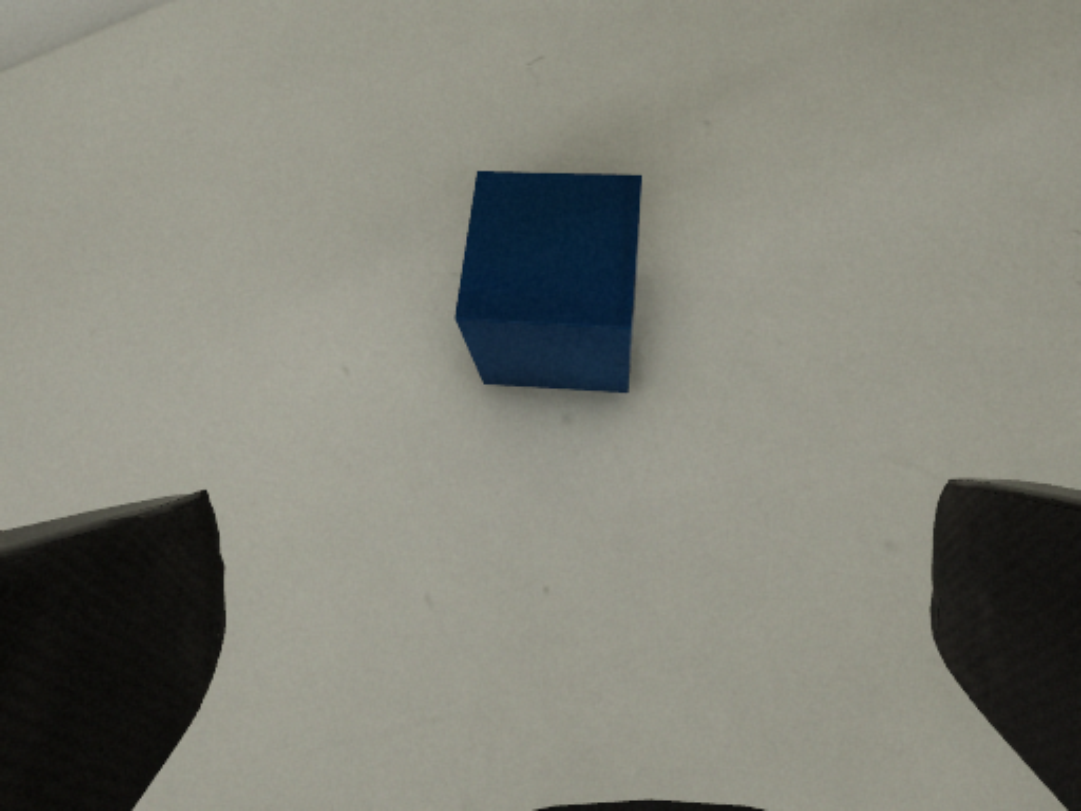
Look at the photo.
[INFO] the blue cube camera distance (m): 0.214
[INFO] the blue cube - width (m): 0.050
